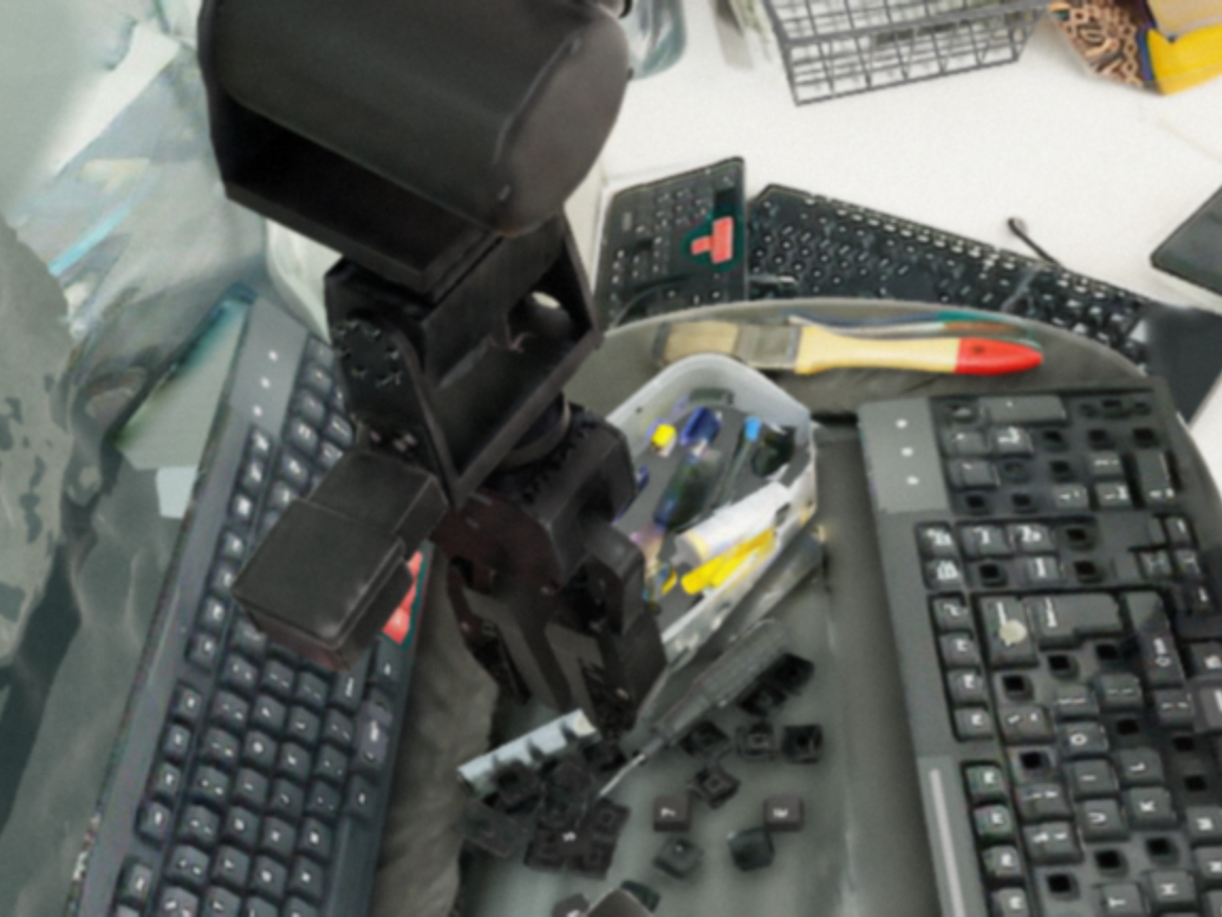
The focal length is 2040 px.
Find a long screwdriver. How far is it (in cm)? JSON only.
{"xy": [769, 637], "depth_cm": 90.2}
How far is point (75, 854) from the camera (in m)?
1.061
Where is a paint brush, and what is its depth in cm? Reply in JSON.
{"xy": [786, 351], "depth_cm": 103.9}
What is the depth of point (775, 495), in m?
0.973
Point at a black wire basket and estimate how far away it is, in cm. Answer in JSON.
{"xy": [966, 13], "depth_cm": 173.0}
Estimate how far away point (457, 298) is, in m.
0.689
